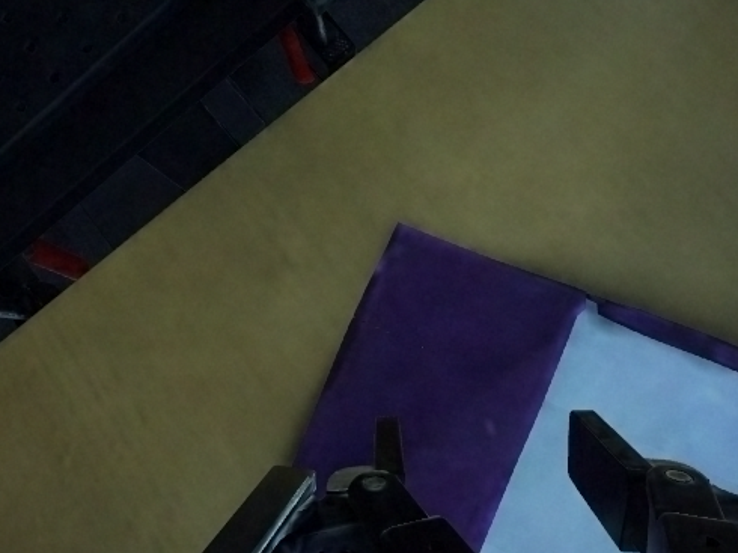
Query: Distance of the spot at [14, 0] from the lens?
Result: 12.5 in.
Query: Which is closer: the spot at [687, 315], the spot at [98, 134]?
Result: The spot at [687, 315].
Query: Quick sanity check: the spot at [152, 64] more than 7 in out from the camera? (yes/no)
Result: Yes.
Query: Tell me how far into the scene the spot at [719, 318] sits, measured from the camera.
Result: 10.4 in.
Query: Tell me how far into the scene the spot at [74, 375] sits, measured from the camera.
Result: 11.4 in.
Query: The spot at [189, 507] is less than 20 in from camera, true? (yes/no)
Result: Yes.
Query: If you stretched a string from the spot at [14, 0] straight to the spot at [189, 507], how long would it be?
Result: 12.1 in.
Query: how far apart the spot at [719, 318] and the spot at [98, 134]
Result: 13.6 in.
